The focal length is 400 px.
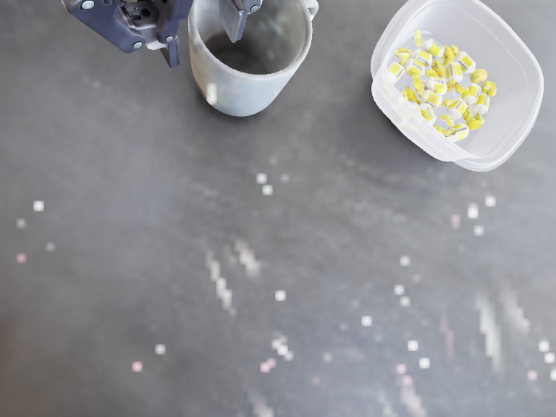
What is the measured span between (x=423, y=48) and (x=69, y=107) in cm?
36.3

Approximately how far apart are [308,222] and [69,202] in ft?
0.69

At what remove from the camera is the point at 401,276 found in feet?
1.30

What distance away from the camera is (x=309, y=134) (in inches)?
15.66

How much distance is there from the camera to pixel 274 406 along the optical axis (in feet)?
1.15

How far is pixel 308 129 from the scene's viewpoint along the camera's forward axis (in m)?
0.40

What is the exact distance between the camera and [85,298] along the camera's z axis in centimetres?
32.9

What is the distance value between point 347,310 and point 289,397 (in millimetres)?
93

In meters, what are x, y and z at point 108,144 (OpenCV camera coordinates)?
(-0.148, -0.056, 0.351)

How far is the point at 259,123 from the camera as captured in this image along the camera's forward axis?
38.7 cm

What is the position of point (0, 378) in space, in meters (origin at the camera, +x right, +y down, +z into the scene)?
(-0.210, 0.129, 0.307)

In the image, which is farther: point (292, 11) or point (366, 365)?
point (366, 365)

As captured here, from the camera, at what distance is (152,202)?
0.35 metres

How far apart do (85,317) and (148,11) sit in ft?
0.79

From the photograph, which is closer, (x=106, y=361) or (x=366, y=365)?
(x=106, y=361)

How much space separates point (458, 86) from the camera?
43.2 cm

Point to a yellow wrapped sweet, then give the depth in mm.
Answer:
(468,62), 437 mm

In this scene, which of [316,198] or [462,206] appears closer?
[316,198]
